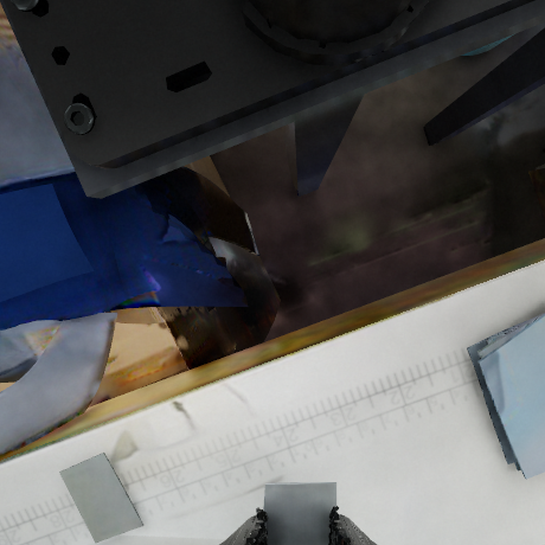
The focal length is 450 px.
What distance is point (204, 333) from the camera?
29.4 cm

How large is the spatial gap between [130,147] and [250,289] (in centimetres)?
53.6

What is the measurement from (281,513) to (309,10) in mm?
149

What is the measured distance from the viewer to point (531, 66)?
1.603ft

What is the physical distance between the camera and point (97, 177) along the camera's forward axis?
16.3 centimetres

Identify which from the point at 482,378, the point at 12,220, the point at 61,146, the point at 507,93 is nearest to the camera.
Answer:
the point at 482,378

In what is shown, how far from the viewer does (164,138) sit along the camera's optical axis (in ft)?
0.493

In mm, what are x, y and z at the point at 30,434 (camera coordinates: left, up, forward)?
(107, -72, 203)

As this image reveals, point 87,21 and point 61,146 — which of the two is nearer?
point 87,21

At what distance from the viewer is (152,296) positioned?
0.252m

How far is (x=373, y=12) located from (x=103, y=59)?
0.084m

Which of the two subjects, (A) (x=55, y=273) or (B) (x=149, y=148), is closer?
(B) (x=149, y=148)

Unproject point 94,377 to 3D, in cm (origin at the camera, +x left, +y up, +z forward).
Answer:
(8.9, -5.3, 22.8)

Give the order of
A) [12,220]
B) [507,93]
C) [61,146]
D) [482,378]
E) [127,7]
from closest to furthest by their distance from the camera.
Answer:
1. [127,7]
2. [482,378]
3. [12,220]
4. [61,146]
5. [507,93]

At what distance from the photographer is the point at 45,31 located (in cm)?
14.9

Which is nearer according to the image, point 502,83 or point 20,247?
point 20,247

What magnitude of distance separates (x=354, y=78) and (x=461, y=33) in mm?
38

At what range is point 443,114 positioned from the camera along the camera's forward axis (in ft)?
2.528

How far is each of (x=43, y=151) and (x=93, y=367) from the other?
0.108 meters

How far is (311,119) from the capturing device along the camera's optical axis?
0.266 meters

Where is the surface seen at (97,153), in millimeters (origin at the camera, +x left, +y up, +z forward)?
(56, 38, 152)

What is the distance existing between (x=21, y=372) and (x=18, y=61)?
15.5 cm

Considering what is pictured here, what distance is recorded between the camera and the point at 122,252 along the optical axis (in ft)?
0.819
